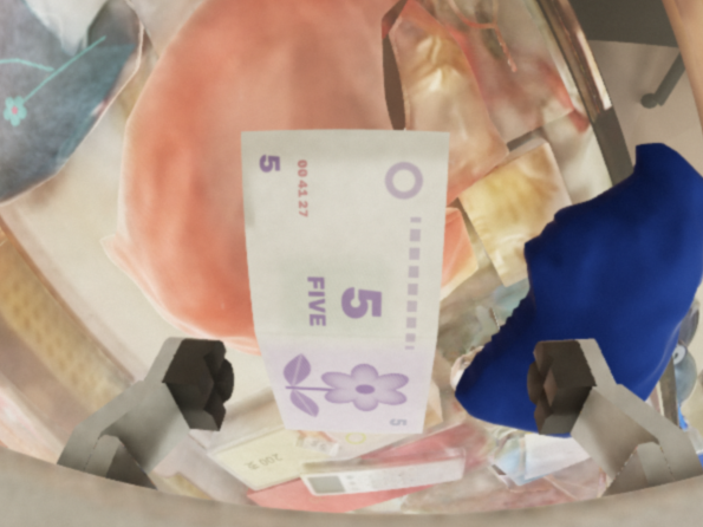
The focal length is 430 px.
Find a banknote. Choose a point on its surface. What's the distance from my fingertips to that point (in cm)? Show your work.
Where the fingertips would meet: at (378, 358), depth ≈ 10.6 cm
Banknote: at (379, 252), depth ≈ 13.5 cm
Ahead = object depth - fingertip depth = 13.5 - 10.6 = 2.9 cm
Right of the fingertips ≈ -0.1 cm
Down from the fingertips ≈ -2.7 cm
Straight-line distance = sqrt(ahead^2 + right^2 + down^2) = sqrt(2.9^2 + (-0.1)^2 + (-2.7)^2) = 4.0 cm
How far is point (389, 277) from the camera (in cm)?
13.8
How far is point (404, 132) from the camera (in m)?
0.123
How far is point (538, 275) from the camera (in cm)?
13.0
